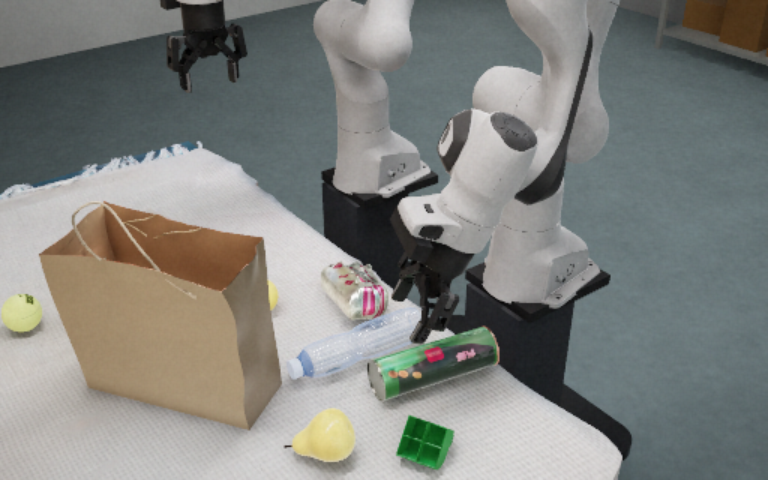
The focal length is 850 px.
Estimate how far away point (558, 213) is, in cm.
143.3
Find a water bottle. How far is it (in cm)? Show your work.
Location: (380, 336)
Edge pixels: (354, 327), (366, 358)
Apparent size = sqrt((366 - 354)^2 + (358 - 327)^2) = 33 px
True size: about 5.4 cm
Distance = focal length * true size / apparent size = 850 * 5.4 / 33 = 139.1 cm
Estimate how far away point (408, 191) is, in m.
1.86
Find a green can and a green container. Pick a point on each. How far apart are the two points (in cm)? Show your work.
Green can: at (447, 363), depth: about 129.6 cm
Green container: at (425, 440), depth: about 118.2 cm
Gap across the image: about 9.9 cm
Depth gap = 129.6 - 118.2 = 11.4 cm
Straight-line distance = sqrt(gap across the image^2 + depth gap^2) = sqrt(9.9^2 + 11.4^2) = 15.1 cm
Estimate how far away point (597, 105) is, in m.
1.28
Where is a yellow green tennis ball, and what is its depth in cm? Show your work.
Location: (23, 311)
Edge pixels: (21, 294), (21, 331)
Apparent size = 331 - 294 = 37 px
True size: about 6.3 cm
Distance = focal length * true size / apparent size = 850 * 6.3 / 37 = 144.7 cm
